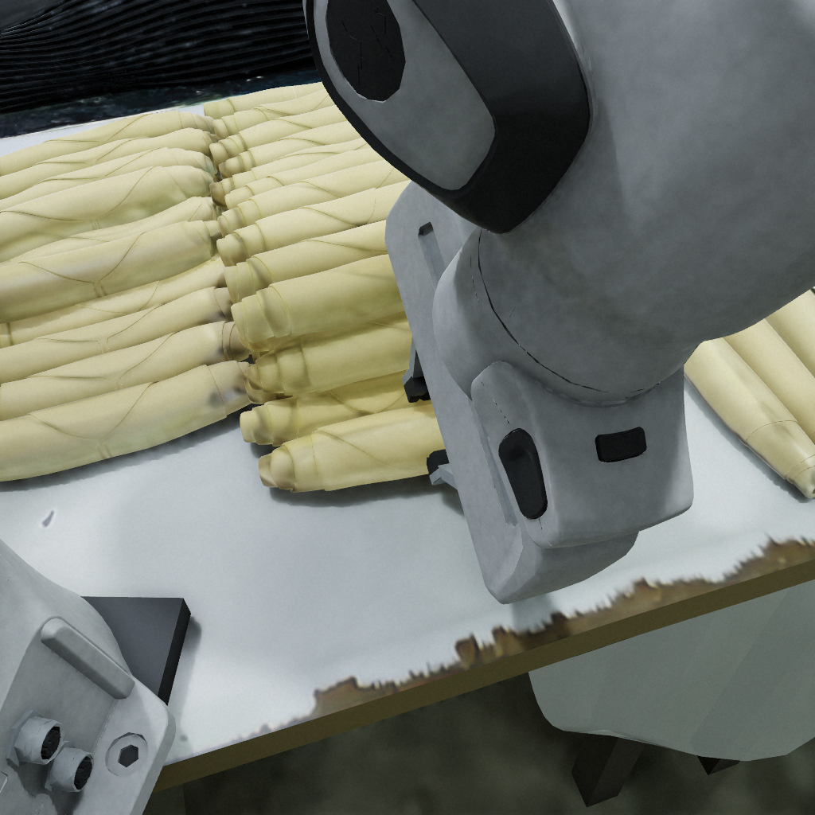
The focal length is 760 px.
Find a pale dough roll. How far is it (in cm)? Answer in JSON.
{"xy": [81, 267], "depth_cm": 48.6}
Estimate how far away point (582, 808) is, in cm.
109.1
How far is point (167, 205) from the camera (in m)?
0.542
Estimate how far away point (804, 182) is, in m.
0.163
